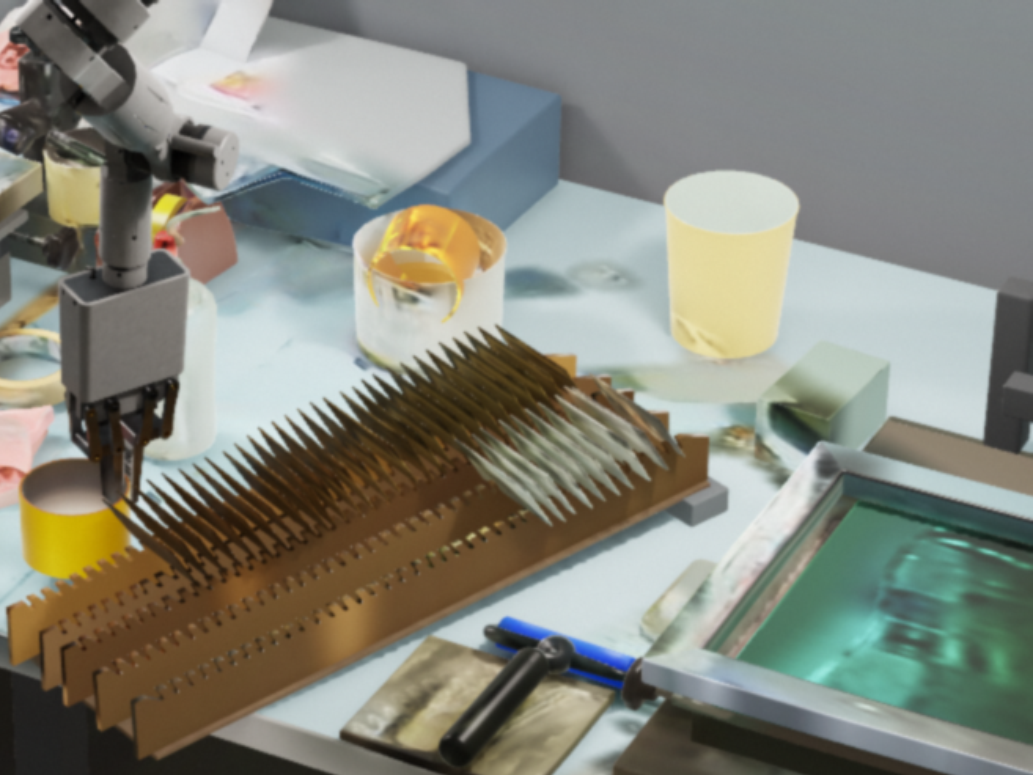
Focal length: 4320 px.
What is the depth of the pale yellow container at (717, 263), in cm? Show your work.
Physical span: about 16.6 cm
Edge pixels: (731, 171), (731, 358)
Span in pixels = 358 - 171 = 187 px
Depth = focal length * physical span / span in pixels = 4320 * 16.6 / 187 = 383.5 cm
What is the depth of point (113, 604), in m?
3.334
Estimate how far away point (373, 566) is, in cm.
340.5
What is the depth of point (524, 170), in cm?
396.6
